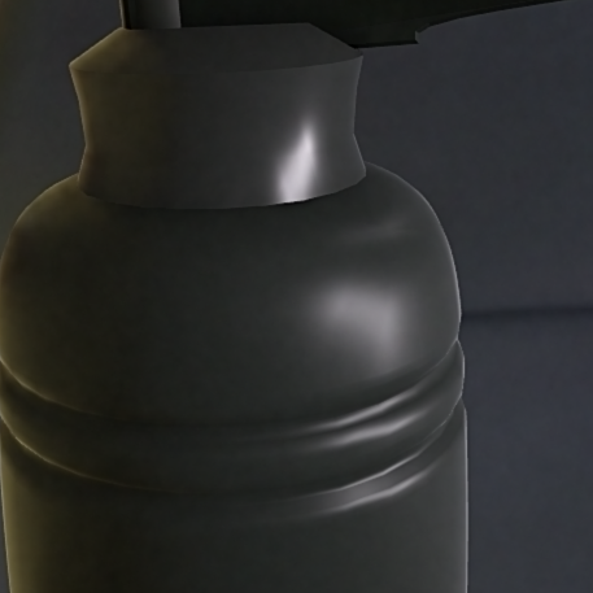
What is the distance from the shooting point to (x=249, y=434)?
5.0 cm

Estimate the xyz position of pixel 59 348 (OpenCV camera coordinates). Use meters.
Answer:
(-0.013, 0.003, 0.051)

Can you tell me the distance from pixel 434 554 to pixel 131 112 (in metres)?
0.032

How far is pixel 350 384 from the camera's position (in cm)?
5.1

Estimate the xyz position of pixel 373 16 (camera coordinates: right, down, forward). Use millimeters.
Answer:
(5, -17, 56)

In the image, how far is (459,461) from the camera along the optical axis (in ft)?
0.199

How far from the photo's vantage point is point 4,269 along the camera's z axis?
56mm

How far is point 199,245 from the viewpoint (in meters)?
0.049

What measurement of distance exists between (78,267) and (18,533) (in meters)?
0.019

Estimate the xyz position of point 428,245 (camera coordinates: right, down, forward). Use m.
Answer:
(0.008, -0.003, 0.056)

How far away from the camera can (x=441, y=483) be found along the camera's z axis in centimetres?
5.8

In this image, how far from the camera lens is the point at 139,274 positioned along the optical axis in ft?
0.161

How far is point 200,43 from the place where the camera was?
2.01 inches

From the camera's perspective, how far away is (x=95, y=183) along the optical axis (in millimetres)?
55

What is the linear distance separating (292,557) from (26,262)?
23mm

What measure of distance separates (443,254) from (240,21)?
0.019 metres
